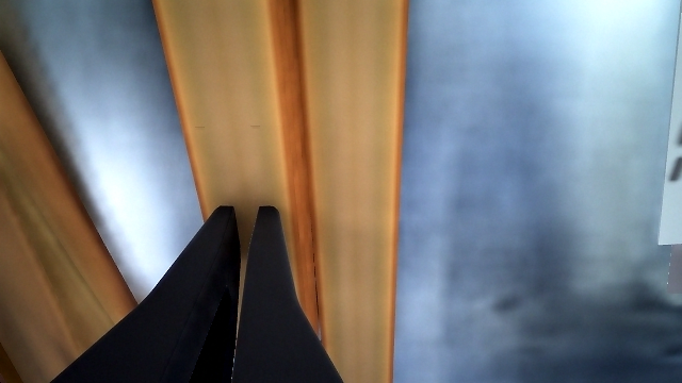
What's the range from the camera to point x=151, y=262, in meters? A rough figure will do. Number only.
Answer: 0.16
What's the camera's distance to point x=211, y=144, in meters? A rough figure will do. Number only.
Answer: 0.12
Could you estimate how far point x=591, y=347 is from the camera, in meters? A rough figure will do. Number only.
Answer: 0.19
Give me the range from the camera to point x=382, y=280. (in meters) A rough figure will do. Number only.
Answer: 0.16
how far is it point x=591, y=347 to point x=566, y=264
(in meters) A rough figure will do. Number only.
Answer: 0.04
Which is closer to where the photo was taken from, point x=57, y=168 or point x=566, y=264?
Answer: point x=57, y=168
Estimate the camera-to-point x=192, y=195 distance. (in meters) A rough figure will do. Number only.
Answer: 0.15
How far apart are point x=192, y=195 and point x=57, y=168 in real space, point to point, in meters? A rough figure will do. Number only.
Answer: 0.03
